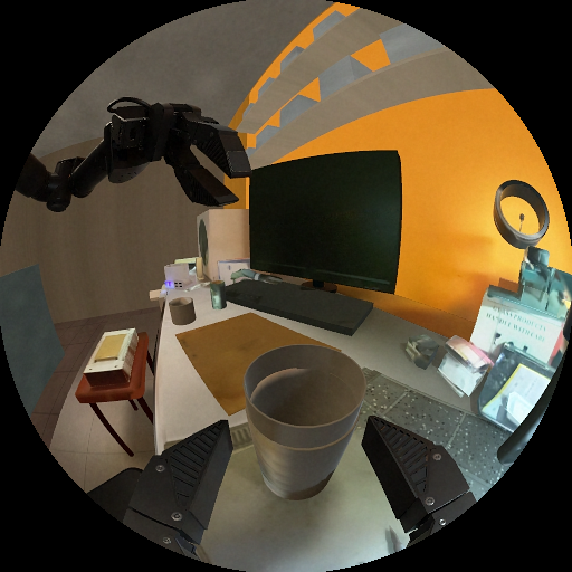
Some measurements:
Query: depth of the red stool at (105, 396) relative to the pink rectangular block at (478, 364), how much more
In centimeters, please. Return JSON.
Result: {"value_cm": 23.3}
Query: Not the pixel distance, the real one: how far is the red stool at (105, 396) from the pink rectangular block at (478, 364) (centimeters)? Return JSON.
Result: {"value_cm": 95.0}
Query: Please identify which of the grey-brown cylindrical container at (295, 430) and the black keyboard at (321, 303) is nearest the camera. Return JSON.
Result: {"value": "grey-brown cylindrical container"}
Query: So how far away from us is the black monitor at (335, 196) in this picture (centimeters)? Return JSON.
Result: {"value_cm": 44.7}
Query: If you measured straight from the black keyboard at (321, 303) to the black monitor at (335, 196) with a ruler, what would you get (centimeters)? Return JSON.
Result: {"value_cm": 26.8}
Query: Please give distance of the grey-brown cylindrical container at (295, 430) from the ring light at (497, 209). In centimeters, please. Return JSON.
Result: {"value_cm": 37.3}
